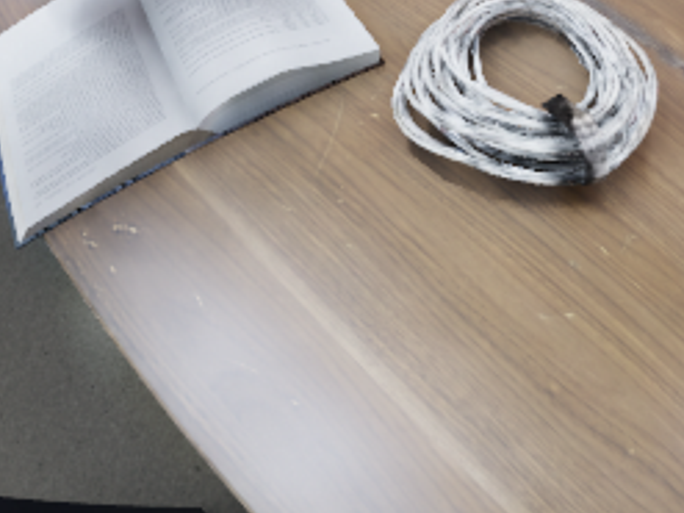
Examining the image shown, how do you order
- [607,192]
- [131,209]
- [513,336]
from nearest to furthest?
[513,336] → [607,192] → [131,209]

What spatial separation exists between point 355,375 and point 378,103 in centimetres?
19.9

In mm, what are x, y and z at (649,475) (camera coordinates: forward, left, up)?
(317, -184, -132)

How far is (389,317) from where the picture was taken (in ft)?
1.221

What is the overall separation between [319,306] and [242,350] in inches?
2.20

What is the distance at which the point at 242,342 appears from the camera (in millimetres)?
374

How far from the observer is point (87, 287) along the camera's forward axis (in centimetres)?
39.9

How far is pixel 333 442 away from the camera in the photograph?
0.345m

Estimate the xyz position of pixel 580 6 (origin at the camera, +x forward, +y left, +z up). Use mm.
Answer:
(413, -178, 192)

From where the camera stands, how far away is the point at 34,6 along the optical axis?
528mm

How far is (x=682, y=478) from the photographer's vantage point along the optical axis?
0.314m

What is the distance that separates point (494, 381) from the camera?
0.351 metres

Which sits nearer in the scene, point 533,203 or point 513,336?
point 513,336

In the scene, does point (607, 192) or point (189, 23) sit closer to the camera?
point (607, 192)

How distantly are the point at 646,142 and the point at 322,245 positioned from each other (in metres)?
0.250

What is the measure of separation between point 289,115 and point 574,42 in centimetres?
22.4

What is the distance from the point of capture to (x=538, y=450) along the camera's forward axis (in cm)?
33.2
